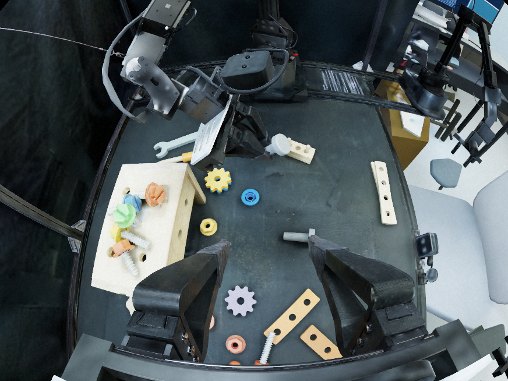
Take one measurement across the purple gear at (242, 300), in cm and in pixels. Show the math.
Real span ≈ 5.3 cm
Endpoints: (224, 299), (256, 302)
Apparent span = √((256 - 224)² + (302 - 299)²) = 32 px
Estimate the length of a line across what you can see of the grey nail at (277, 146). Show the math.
Real span ≈ 3.5 cm
Endpoints: (270, 154), (287, 138)
Apparent span = √((287 - 270)² + (154 - 138)²) = 23 px
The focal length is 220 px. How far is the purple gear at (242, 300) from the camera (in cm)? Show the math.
Depth = focal length · real span / apparent span = 220 · 5.3 / 32 = 36.4 cm
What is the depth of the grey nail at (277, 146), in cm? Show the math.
Depth = focal length · real span / apparent span = 220 · 3.5 / 23 = 33.5 cm
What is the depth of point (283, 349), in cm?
32.6
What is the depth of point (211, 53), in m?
0.630
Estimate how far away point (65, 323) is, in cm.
32.3
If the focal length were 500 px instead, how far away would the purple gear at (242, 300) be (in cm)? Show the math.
Depth = focal length · real span / apparent span = 500 · 5.3 / 32 = 82.8 cm
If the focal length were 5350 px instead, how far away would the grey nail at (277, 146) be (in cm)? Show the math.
Depth = focal length · real span / apparent span = 5350 · 3.5 / 23 = 814.1 cm
